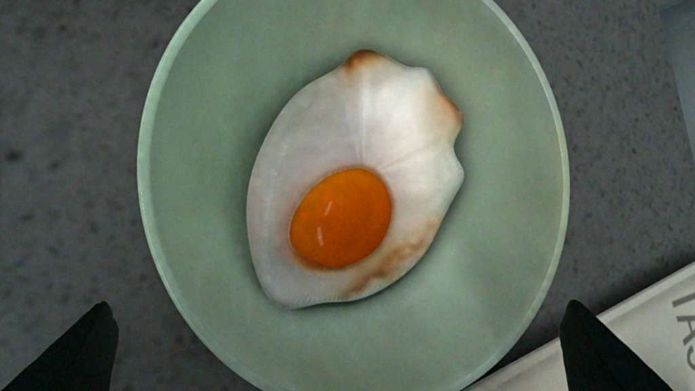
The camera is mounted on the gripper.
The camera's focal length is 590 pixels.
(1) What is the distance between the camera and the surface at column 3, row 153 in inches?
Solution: approximately 7.3 inches
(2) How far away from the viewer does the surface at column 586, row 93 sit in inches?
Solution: approximately 11.3 inches
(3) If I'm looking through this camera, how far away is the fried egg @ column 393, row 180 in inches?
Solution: approximately 8.3 inches
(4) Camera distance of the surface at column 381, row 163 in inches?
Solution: approximately 8.3 inches
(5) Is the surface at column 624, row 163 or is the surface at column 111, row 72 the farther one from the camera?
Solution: the surface at column 624, row 163
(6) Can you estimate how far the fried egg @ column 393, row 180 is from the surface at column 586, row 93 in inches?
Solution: approximately 5.3 inches
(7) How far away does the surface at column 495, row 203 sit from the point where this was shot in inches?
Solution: approximately 8.3 inches
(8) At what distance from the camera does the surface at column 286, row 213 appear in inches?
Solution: approximately 7.9 inches
